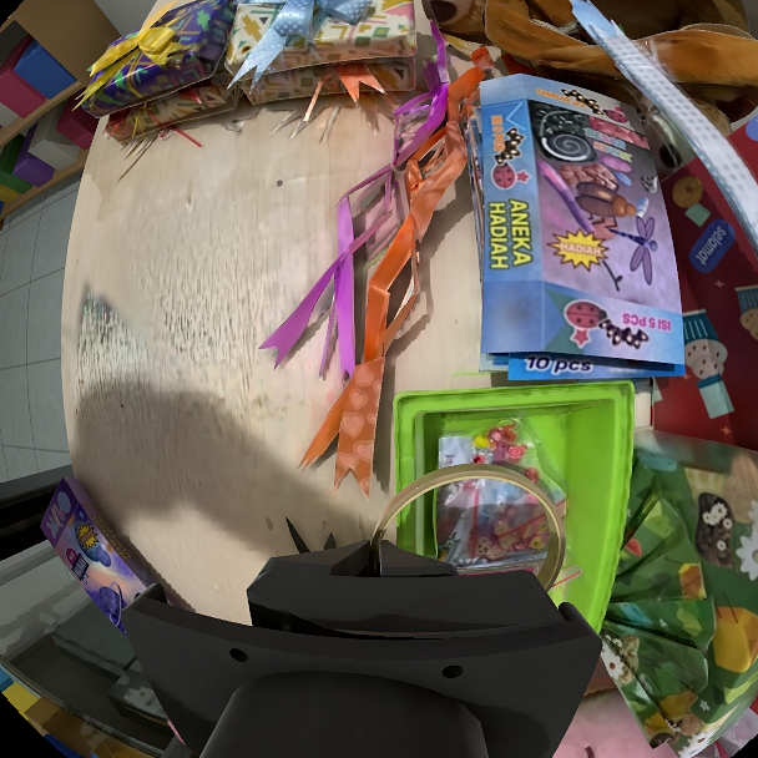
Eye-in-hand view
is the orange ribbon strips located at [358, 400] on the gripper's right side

no

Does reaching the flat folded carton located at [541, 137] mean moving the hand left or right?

right

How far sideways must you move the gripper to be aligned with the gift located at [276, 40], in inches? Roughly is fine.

left 3

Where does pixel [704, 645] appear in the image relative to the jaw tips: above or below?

below

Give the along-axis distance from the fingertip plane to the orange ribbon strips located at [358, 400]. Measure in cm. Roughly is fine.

7

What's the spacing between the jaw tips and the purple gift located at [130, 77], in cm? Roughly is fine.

39

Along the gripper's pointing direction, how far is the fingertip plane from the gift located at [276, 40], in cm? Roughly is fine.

2

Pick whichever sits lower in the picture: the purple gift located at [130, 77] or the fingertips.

the fingertips

